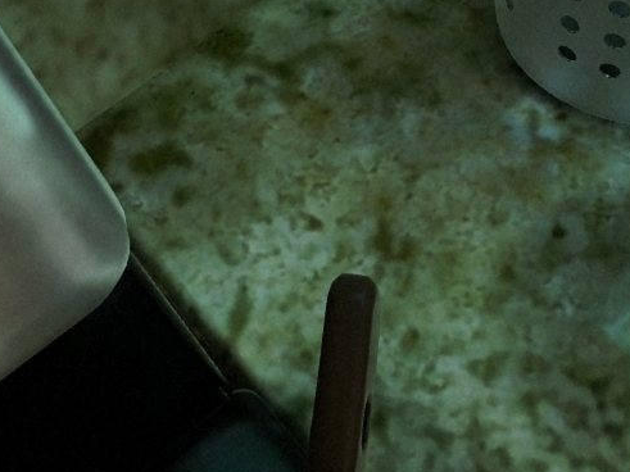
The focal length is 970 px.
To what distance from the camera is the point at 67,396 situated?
24.8 centimetres

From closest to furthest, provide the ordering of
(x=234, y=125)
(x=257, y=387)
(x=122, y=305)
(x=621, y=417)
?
(x=122, y=305) < (x=621, y=417) < (x=257, y=387) < (x=234, y=125)

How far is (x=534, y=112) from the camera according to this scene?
0.349 metres

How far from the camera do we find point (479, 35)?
36.9 centimetres

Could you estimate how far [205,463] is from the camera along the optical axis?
11.73 inches

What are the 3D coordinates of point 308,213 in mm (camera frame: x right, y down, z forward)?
(-2, -8, 344)

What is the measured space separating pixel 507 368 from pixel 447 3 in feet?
0.505

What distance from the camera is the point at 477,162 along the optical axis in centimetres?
34.2

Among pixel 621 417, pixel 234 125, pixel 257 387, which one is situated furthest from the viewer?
pixel 234 125

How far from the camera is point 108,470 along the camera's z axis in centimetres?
28.8

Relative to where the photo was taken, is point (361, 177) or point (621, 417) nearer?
point (621, 417)

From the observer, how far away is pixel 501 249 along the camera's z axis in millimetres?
325

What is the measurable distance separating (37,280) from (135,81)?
211mm

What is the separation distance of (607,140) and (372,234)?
0.295 ft

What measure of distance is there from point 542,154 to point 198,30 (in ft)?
0.468

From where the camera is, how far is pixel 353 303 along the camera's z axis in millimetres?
202

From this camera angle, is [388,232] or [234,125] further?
[234,125]

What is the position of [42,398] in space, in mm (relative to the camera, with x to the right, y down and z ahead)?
(-67, 40, 241)

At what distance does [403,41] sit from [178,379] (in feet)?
0.549

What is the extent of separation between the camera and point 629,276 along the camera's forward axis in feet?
1.025

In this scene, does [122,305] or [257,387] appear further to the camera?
[257,387]

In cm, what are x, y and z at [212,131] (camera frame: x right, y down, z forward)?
(-3.9, -4.0, 36.8)

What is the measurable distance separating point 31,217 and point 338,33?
0.759 feet
